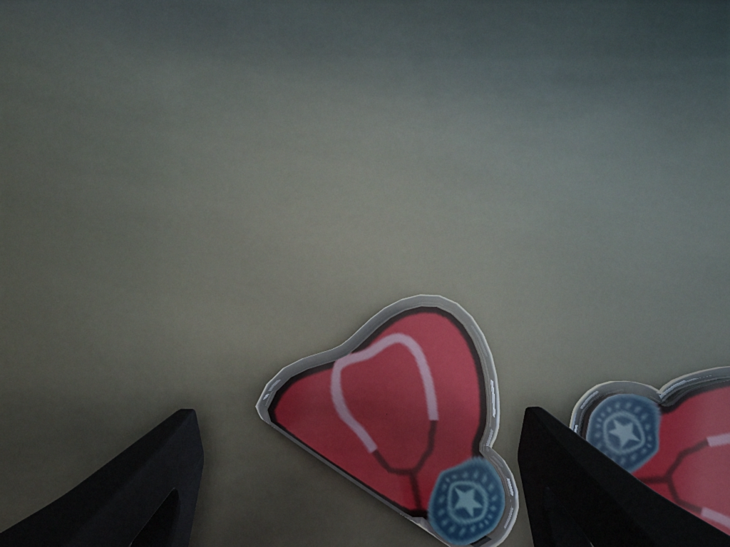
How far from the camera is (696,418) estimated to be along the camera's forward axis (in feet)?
0.392

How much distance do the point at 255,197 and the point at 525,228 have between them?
6.4cm

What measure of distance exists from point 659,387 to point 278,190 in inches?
3.88

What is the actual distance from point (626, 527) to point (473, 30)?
0.375ft

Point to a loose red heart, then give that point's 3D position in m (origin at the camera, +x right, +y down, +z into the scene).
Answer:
(362, 403), at (-0.001, 0.028, 0.120)

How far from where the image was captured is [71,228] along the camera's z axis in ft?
0.424

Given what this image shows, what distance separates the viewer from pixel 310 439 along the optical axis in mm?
119

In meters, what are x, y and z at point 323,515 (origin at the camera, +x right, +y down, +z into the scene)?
(-0.009, 0.053, 0.120)

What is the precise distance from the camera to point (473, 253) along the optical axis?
5.04 inches

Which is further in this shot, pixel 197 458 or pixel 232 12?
pixel 232 12

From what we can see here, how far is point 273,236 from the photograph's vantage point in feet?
0.423

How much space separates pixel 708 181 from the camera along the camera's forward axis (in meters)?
0.130

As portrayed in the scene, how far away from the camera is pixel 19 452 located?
12.2 centimetres

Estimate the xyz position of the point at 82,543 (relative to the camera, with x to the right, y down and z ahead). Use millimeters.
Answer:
(-34, 33, 66)

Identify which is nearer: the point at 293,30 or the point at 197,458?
the point at 197,458

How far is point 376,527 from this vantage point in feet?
0.392

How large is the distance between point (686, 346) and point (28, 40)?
0.174m
